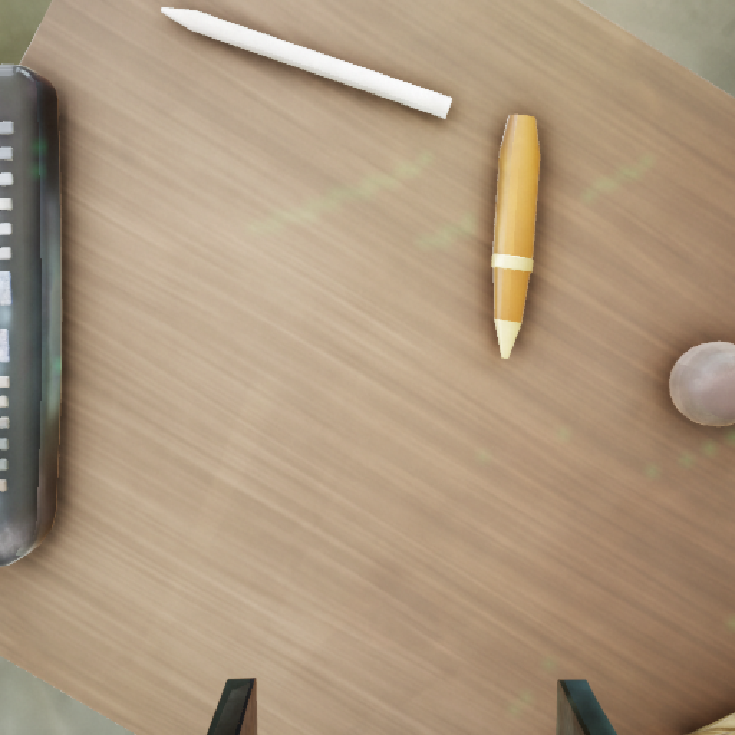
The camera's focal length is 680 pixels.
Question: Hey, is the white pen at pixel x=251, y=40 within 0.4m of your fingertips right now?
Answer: yes

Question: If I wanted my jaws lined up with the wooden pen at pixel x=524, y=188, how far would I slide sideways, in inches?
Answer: Close to 2.2in to the right.

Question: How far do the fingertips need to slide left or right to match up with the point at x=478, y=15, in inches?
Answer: Close to 1.5in to the right.

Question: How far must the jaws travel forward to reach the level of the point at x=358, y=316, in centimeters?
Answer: 13.8cm or so.

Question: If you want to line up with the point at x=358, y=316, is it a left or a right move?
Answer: Left.

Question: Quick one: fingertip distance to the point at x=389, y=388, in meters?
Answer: Distance is 0.151m.

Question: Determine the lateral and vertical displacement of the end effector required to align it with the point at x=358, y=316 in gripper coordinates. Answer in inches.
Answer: Move the gripper 0.6in to the left and 3.7in up.

